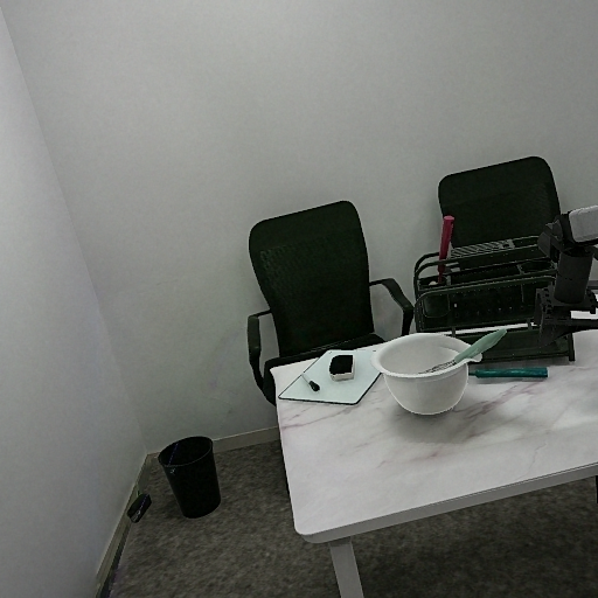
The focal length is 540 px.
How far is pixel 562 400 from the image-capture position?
1.10m

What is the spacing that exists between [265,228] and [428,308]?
1.02 metres

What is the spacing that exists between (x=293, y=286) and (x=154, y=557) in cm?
114.2

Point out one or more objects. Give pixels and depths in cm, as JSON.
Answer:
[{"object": "teal handled utensil", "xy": [521, 373], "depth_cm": 120.8}, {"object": "white bowl", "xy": [445, 390], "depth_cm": 108.2}, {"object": "magenta handled utensil", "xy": [449, 223], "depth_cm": 127.9}, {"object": "whisk", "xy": [472, 350], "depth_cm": 107.3}]

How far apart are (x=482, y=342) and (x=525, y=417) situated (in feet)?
0.58

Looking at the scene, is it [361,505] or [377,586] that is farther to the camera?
[377,586]

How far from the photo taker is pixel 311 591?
1.67m

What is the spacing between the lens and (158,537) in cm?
207.7

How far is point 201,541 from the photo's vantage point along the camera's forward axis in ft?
6.58

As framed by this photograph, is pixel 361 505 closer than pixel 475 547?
Yes

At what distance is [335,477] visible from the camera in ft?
3.35

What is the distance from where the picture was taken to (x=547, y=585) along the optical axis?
59.67 inches

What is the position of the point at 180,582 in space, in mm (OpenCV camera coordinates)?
(-400, 957, 1829)

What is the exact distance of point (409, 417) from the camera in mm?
1166

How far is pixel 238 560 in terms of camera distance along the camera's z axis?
1870mm

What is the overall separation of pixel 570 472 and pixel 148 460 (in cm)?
207.4

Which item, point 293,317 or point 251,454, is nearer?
point 293,317

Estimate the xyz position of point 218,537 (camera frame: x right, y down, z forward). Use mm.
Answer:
(-296, 883, 2002)
